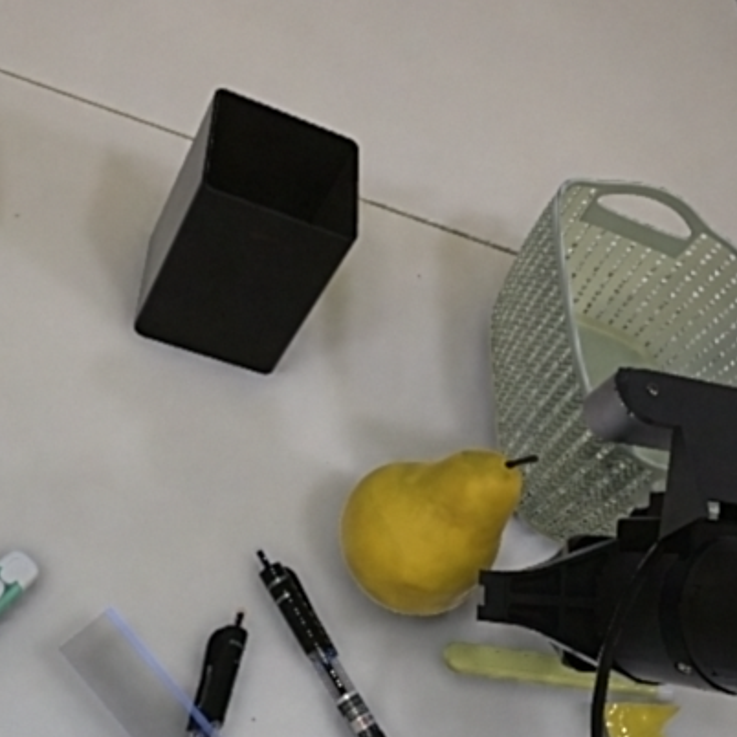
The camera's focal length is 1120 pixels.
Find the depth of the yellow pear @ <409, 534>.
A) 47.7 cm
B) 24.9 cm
A)
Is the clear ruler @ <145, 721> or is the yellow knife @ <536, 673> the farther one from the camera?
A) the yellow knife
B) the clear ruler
A)
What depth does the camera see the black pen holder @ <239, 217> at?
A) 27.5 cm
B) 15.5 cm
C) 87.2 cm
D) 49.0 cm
D)
